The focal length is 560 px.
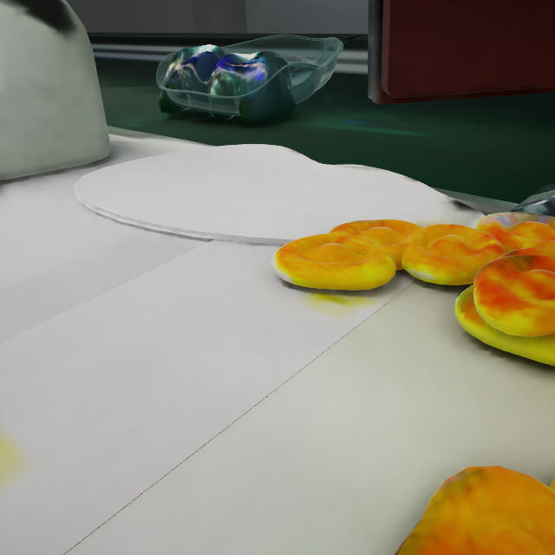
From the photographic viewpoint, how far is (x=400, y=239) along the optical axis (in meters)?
0.153

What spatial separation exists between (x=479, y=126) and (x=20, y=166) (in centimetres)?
23.8

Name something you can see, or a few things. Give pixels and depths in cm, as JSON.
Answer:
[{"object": "clear plastic shell", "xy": [244, 90], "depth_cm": 32.9}]

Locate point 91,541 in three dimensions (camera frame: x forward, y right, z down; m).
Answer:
(0.079, -0.026, 0.038)

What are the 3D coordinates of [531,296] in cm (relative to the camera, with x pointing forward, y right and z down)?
(10.9, 5.0, 0.4)

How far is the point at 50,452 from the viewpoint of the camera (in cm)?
9.5

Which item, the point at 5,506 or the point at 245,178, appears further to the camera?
the point at 245,178

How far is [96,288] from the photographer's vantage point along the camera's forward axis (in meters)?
0.149

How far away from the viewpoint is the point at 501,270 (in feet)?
0.383

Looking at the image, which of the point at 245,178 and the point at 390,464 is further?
the point at 245,178

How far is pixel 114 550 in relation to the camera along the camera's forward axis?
77mm

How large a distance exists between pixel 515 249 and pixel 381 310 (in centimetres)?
4.2

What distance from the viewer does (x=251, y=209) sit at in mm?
186

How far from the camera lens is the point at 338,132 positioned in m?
0.315

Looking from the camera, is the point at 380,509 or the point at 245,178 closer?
the point at 380,509

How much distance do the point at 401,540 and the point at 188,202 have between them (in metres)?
0.144

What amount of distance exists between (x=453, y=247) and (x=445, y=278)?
0.012 metres

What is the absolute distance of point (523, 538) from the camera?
67mm
